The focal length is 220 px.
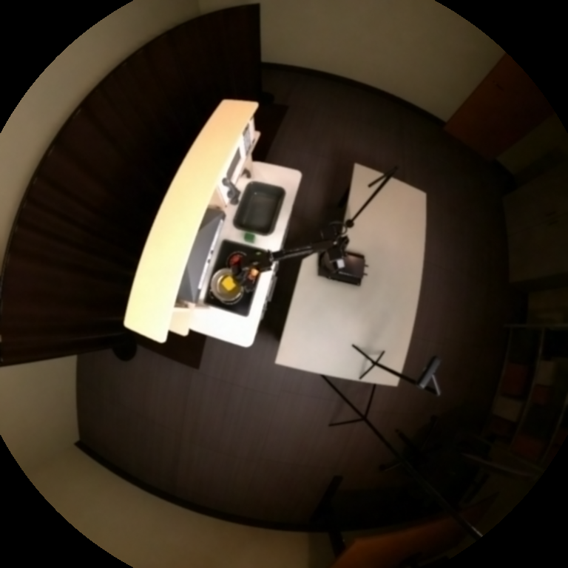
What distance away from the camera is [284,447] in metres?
1.277

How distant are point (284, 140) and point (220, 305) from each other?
147.3cm

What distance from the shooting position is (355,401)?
134.1cm

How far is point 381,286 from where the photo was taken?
0.994 metres

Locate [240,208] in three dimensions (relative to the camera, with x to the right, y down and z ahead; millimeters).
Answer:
(-184, -319, 894)

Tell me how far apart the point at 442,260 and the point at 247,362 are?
5.586 ft

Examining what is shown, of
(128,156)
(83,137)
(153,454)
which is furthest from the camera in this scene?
(153,454)

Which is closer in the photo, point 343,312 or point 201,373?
point 343,312

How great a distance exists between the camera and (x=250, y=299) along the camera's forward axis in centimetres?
84.2

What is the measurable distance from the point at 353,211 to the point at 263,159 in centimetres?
92.3

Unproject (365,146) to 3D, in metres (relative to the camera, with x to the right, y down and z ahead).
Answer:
(0.717, -1.204, 1.594)

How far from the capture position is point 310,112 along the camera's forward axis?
63.78 inches

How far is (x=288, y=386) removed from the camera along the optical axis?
1.338m

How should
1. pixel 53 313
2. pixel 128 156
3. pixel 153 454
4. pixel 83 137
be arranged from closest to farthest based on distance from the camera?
1. pixel 83 137
2. pixel 53 313
3. pixel 128 156
4. pixel 153 454

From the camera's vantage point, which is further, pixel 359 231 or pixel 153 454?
pixel 153 454

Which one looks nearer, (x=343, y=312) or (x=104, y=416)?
(x=343, y=312)

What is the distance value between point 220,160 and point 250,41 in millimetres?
1592

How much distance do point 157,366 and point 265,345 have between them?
0.791m

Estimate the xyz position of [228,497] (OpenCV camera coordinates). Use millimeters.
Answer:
(-456, 1767, 1184)

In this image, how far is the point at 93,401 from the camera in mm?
1220

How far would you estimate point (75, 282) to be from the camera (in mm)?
790

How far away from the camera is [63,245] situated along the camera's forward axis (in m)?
0.655

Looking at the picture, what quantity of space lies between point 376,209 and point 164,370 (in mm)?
1664
